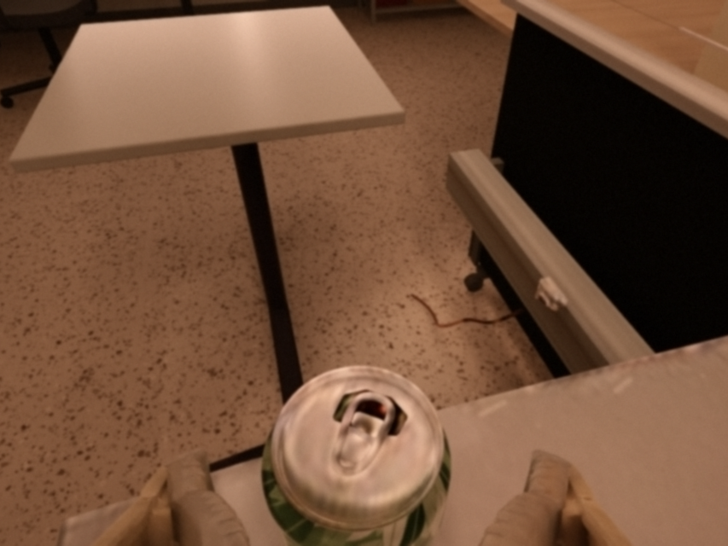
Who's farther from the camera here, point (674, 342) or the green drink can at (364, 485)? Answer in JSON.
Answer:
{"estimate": "point (674, 342)"}
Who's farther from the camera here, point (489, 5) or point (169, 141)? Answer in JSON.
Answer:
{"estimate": "point (489, 5)"}
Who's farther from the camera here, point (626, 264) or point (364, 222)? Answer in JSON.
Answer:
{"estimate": "point (364, 222)"}
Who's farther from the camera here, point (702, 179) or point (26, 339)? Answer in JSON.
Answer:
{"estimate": "point (26, 339)"}
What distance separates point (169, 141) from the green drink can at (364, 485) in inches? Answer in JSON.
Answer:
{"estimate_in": 31.1}
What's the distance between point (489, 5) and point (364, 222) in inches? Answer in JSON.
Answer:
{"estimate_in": 32.5}
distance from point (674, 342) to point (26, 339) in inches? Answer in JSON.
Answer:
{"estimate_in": 65.4}
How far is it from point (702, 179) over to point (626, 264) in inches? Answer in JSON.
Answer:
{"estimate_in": 8.6}
